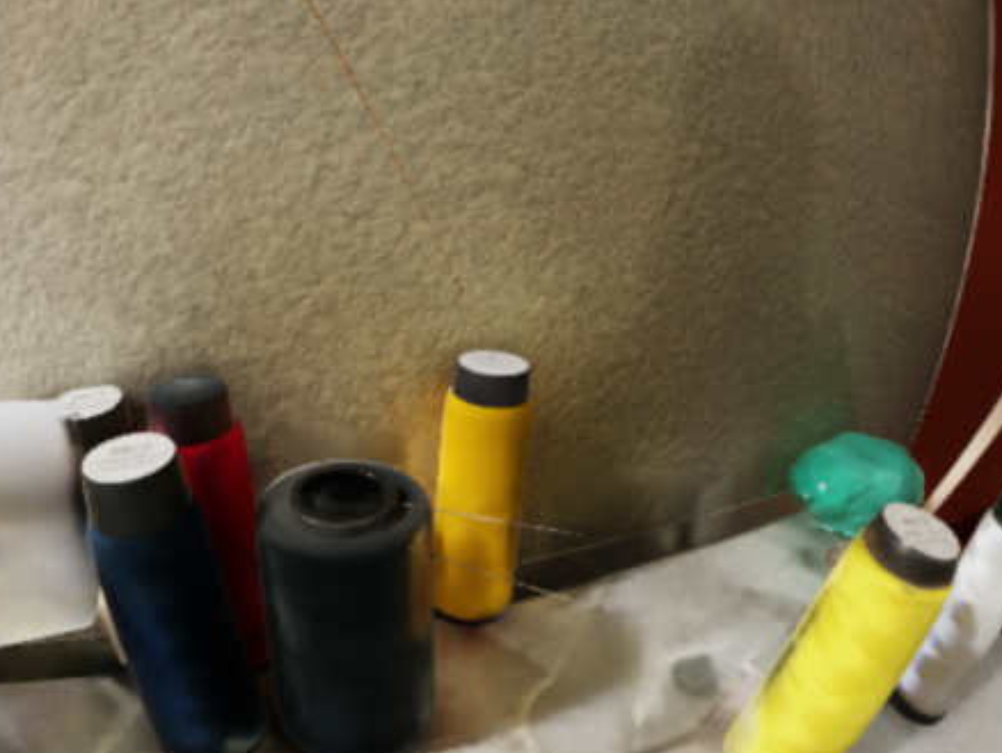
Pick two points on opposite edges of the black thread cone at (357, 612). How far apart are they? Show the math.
Actual size ≈ 5.7 cm
Opposite edges: (263, 612), (434, 612)
Size in pixels = 434 - 263 = 171 px
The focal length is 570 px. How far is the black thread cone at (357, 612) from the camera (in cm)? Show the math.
Depth = focal length × actual size / size in pixels = 570 × 5.7 / 171 = 19.0 cm
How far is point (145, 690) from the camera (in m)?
0.168
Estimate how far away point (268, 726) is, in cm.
21.1
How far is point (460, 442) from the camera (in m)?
0.229
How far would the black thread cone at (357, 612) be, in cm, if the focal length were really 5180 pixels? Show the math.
Depth = focal length × actual size / size in pixels = 5180 × 5.7 / 171 = 172.7 cm
